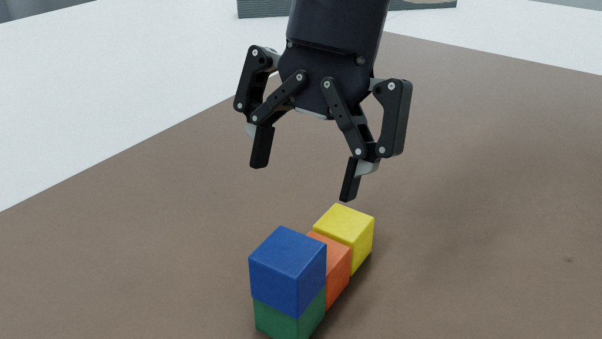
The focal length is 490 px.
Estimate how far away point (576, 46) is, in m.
1.12
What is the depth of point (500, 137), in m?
0.77
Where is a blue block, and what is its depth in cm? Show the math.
Pixel: (287, 289)
Opposite edges: (268, 306), (304, 234)
Size in pixels = √((304 − 268)² + (306 − 234)²) = 80 px
Actual size ≈ 6.9 cm
Depth = focal length × actual size / size in pixels = 490 × 6.9 / 80 = 42.3 cm
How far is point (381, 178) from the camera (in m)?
0.67
